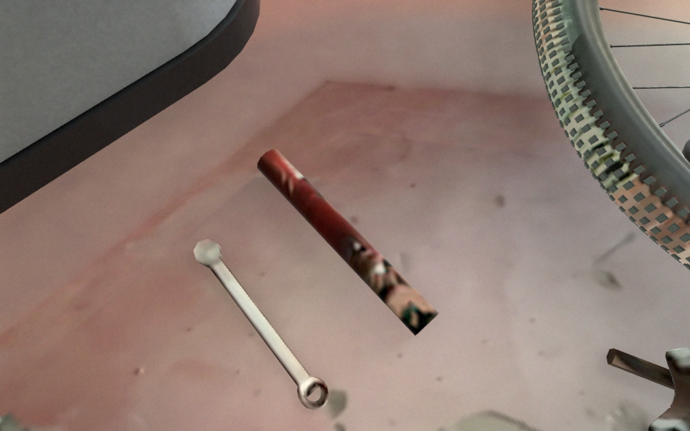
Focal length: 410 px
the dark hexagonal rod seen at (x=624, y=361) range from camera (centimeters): 35.1
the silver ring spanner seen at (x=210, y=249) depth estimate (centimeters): 40.7
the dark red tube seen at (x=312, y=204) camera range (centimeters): 39.9
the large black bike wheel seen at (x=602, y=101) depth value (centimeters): 37.5
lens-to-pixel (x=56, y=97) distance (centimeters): 35.1
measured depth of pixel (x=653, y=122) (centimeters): 38.4
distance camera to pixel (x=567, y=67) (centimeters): 39.9
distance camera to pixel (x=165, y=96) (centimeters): 42.1
